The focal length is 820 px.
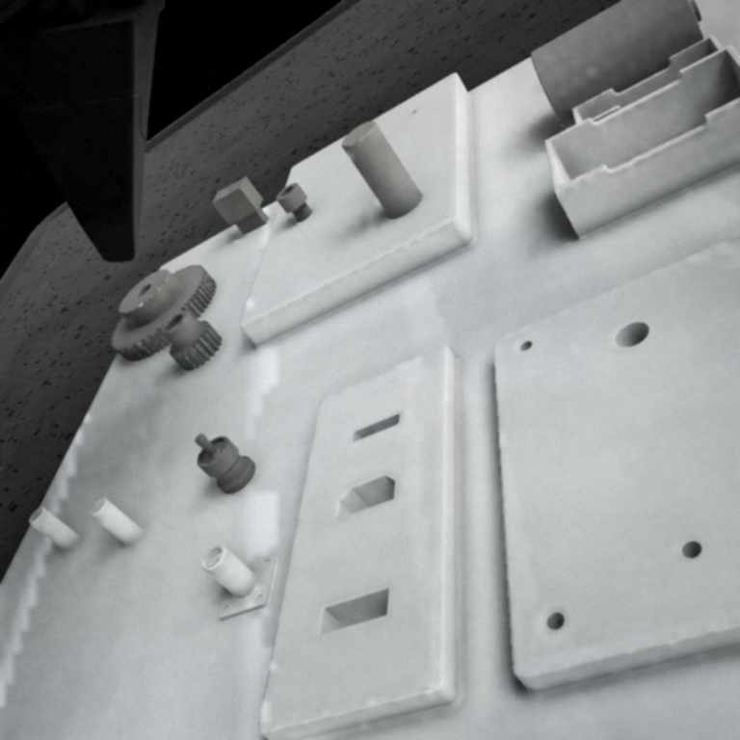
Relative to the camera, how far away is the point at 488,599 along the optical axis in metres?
0.189

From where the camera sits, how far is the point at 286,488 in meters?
0.266

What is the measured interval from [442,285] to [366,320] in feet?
0.110

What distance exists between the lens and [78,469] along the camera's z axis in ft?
1.204

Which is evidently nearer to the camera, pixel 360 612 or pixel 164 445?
pixel 360 612

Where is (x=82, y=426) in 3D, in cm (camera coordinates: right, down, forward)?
(-14.1, 2.8, 40.0)

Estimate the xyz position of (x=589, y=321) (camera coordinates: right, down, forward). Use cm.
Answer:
(6.1, -1.4, 22.7)

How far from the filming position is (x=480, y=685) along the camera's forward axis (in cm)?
17.5

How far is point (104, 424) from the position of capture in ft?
1.268

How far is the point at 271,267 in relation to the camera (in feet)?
1.216

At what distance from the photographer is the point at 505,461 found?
20.7 centimetres

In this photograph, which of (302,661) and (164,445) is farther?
(164,445)

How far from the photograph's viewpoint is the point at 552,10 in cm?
46.5

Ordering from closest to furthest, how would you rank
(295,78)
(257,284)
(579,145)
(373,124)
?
(579,145) < (373,124) < (257,284) < (295,78)

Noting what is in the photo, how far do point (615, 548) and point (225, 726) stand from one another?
0.109 metres

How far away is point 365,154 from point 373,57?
325mm

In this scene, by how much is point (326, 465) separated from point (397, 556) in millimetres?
52
